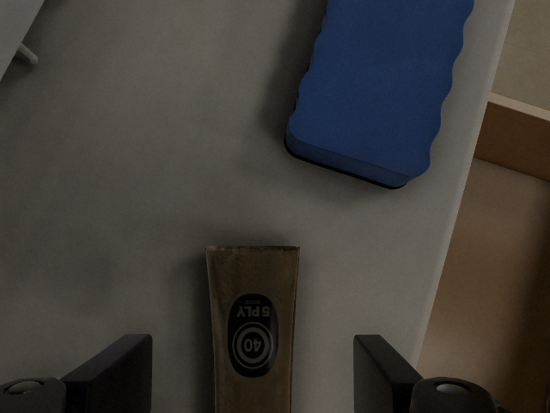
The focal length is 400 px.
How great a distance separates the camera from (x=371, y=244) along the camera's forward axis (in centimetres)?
15.7

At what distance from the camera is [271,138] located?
6.39 inches

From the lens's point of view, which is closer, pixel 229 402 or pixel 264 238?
pixel 229 402

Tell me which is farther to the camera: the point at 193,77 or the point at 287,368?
the point at 193,77

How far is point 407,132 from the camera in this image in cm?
14.1

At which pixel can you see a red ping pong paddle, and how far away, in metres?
(248, 379), 0.127 metres

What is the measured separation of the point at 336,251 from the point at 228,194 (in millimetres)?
48

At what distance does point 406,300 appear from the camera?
155 millimetres

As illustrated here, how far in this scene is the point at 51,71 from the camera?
0.539 ft

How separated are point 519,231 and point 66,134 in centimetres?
56.6

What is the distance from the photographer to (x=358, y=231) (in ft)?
0.518

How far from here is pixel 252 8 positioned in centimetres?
17.0

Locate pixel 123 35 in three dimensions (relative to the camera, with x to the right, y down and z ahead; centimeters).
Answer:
(-6.3, -7.1, 16.7)

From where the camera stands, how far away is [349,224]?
158 millimetres

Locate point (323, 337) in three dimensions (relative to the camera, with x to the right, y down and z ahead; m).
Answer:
(0.018, 0.050, 0.152)

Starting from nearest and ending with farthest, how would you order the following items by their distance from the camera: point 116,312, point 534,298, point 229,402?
1. point 229,402
2. point 116,312
3. point 534,298

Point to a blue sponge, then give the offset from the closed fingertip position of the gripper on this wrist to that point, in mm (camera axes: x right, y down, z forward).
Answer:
[359,87], offset (36, -88, 32)

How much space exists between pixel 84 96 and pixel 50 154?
27 mm
